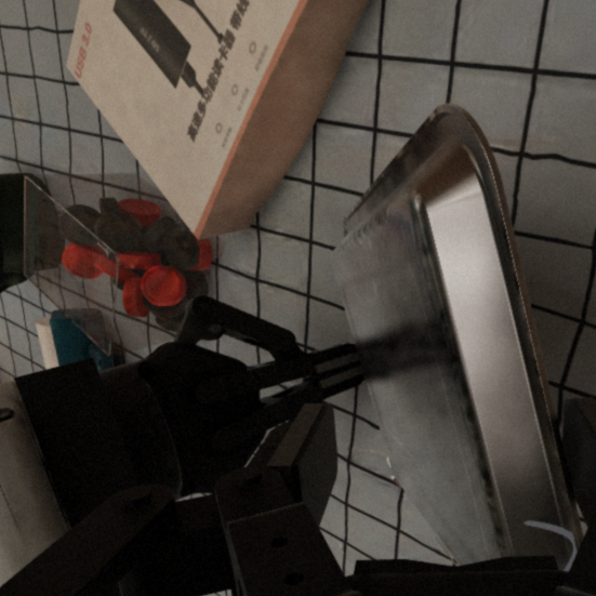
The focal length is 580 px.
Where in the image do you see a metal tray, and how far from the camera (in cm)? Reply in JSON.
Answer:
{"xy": [480, 454], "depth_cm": 14.4}

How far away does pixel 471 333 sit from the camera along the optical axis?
0.140 m

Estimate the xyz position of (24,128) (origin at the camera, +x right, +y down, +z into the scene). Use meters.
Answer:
(-0.232, -0.149, 0.633)

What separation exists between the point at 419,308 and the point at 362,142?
206 mm

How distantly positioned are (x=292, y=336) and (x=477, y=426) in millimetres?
206

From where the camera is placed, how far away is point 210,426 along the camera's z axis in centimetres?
32.2

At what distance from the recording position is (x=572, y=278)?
0.270 m

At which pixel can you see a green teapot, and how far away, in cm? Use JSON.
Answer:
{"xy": [2, 207], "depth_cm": 60.0}

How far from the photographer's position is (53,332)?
58.3 centimetres

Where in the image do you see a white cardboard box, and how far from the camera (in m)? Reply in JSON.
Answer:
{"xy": [236, 64], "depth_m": 0.344}

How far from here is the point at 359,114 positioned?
350 millimetres

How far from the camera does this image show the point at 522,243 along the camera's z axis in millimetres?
288

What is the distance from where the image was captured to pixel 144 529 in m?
0.103

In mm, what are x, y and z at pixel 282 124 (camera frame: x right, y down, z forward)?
(-2, -99, 362)

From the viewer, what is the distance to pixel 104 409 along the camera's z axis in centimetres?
24.3
